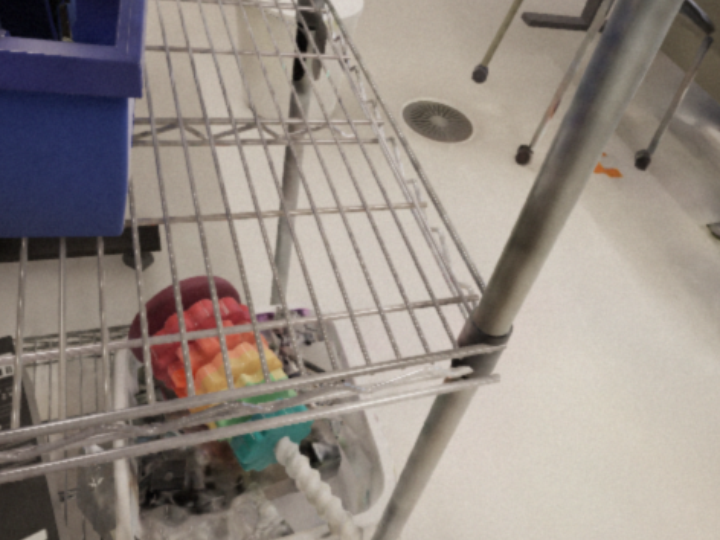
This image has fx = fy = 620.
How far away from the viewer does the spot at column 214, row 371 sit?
78 cm
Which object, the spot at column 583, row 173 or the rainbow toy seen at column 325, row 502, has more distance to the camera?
the rainbow toy seen at column 325, row 502
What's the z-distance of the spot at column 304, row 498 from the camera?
91 cm
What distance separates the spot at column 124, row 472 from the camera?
77 cm
